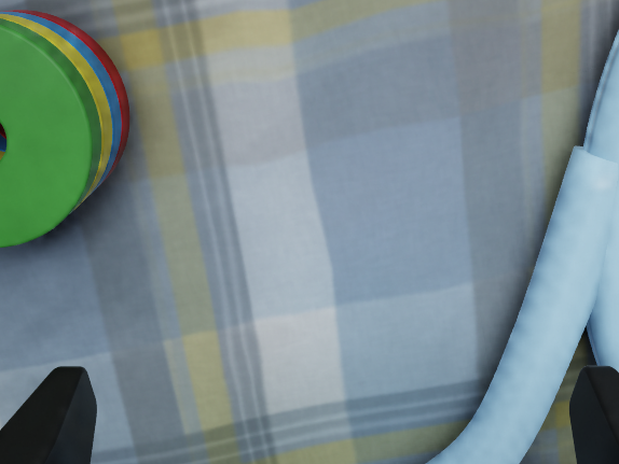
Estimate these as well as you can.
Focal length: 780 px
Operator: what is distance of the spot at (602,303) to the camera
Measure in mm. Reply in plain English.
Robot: Close to 173 millimetres.
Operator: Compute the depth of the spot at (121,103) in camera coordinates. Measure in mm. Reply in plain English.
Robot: About 171 millimetres from the camera.
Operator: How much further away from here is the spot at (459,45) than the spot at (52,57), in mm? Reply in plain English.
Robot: Roughly 30 millimetres farther from the camera.
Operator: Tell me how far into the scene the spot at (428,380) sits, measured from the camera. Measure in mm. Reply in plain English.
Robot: Close to 199 millimetres.
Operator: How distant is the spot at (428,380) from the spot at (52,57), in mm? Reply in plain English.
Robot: roughly 118 millimetres
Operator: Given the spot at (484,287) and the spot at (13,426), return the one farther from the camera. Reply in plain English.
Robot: The spot at (484,287) is further away.
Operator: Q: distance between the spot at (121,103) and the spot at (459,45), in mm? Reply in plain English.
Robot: I get 75 millimetres.
